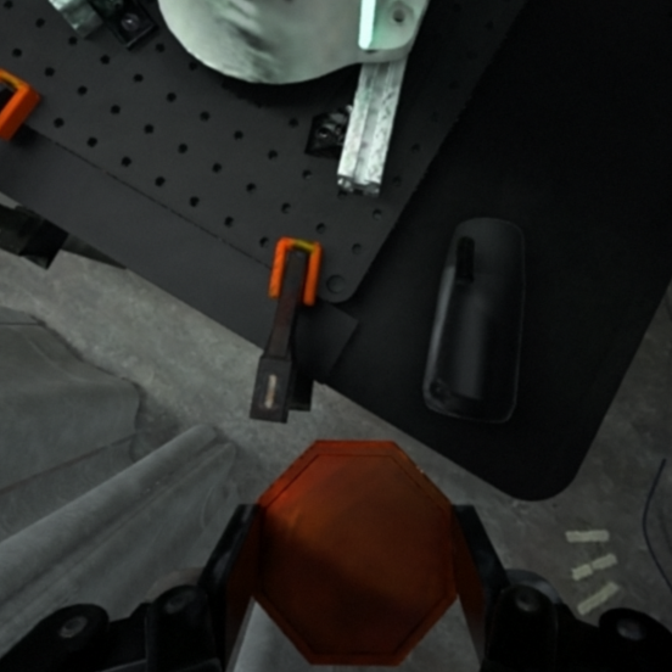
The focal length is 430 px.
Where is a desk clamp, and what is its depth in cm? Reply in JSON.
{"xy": [280, 395], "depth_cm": 22.3}
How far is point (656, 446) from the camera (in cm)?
109.0
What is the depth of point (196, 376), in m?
1.09
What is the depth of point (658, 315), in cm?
113.9
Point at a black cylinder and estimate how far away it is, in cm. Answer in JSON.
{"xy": [477, 283], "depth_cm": 23.7}
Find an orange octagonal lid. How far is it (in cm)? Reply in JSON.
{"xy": [320, 518], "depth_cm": 13.6}
